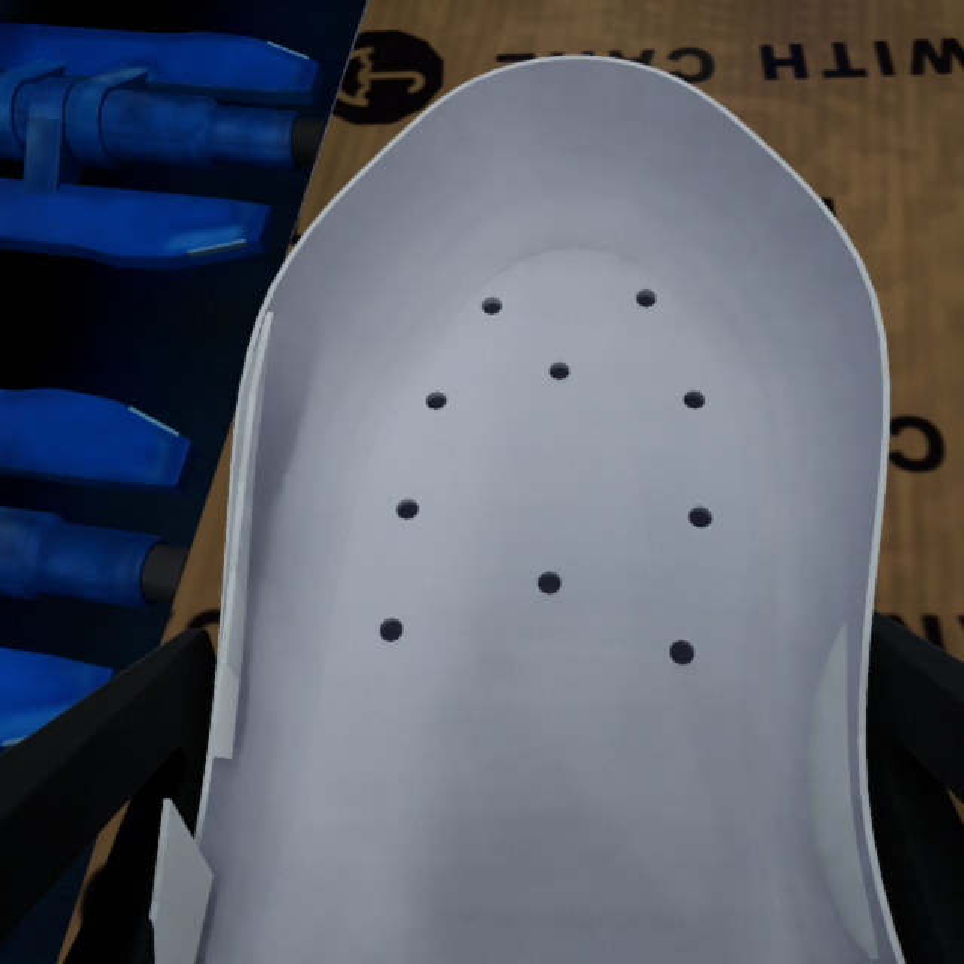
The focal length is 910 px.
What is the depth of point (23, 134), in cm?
28.7
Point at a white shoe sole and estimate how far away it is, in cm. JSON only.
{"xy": [612, 594], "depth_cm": 12.1}
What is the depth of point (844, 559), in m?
0.110
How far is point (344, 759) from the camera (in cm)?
11.6
